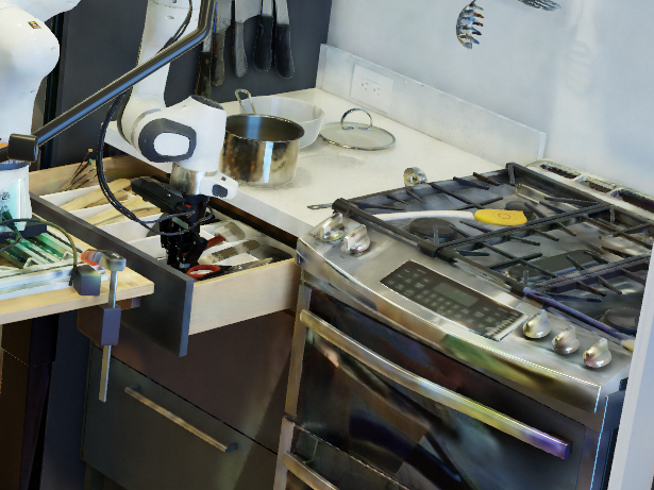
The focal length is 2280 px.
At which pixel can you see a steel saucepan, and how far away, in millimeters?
[265,153], 4525 millimeters

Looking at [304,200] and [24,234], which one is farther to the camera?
[304,200]

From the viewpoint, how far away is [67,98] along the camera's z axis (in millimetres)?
4731

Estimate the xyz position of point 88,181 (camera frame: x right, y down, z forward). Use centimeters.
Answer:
(-50.2, -13.4, 480.3)

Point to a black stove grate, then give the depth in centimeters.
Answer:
(498, 175), 467.6 centimeters

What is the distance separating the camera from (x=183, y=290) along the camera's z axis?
4195 mm

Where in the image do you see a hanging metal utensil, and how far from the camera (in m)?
(466, 15), 4.443 m

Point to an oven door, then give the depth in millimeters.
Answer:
(404, 412), 4240 millimeters

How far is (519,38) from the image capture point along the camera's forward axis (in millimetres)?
4808

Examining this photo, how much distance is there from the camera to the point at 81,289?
3.98m

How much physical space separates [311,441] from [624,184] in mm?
846

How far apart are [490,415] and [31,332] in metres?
0.89

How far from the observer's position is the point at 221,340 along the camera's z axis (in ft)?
15.39

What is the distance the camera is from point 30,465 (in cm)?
438.2

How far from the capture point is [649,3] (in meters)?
4.54

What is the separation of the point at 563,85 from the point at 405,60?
454mm

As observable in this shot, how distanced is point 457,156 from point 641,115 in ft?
1.53

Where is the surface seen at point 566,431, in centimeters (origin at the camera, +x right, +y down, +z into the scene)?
(41.5, 32.2, 396.3)

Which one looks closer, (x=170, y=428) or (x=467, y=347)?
(x=467, y=347)

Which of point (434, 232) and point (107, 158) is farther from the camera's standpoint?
point (107, 158)

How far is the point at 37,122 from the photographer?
473.3 cm
